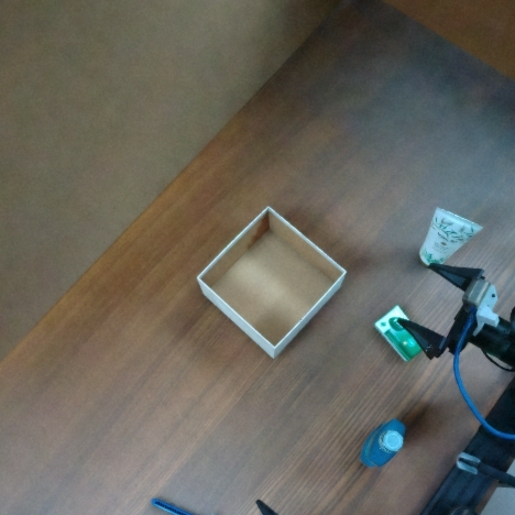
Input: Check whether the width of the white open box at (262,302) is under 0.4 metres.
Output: Yes.
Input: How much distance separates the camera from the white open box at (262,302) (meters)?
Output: ~1.184 metres.
